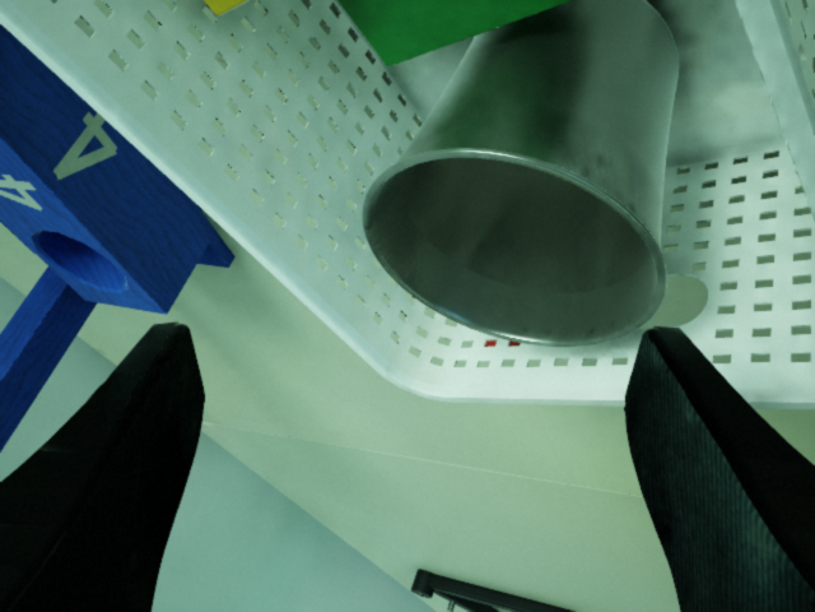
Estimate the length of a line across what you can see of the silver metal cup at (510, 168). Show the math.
Actual size ≈ 6.5 cm
Opposite edges: (396, 162), (664, 177)
Apparent size = √((664 - 396)² + (177 - 162)²) = 268 px
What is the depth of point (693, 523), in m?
0.12
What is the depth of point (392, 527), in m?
0.82
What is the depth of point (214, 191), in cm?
20.5
